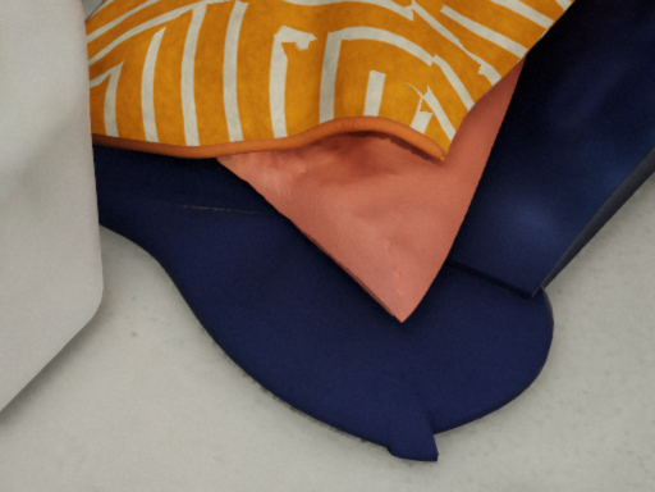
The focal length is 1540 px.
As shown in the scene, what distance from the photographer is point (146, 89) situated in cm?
66.3

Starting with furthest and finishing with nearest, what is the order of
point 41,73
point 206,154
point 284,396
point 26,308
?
point 206,154 > point 284,396 > point 26,308 > point 41,73

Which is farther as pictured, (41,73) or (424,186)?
(424,186)

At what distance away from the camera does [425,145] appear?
0.621 meters

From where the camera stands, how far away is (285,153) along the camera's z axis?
2.137ft

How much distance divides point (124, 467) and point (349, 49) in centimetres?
19.2

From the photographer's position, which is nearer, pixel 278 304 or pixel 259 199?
pixel 278 304

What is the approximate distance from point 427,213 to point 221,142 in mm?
101

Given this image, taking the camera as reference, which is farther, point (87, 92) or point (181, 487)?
point (181, 487)

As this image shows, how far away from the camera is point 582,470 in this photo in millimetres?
604

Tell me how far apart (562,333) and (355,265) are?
10.0 centimetres

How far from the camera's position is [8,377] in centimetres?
58.3

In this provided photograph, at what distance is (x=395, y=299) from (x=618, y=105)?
15.0 cm

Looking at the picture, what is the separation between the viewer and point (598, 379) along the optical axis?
0.636m

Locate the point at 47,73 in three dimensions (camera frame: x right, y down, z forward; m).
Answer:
(-0.096, -0.059, 0.529)

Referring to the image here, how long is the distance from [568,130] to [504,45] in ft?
0.151

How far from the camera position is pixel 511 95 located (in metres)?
0.681

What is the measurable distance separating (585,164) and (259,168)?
13.9 centimetres

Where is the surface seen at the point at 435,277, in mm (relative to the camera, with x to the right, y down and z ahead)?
(45, 13, 639)

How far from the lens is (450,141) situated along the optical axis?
62.8cm

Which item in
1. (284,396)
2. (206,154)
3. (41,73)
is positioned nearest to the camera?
(41,73)

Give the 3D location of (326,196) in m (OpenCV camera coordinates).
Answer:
(0.000, -0.020, 0.618)

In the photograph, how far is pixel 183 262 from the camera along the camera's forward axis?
0.644 metres
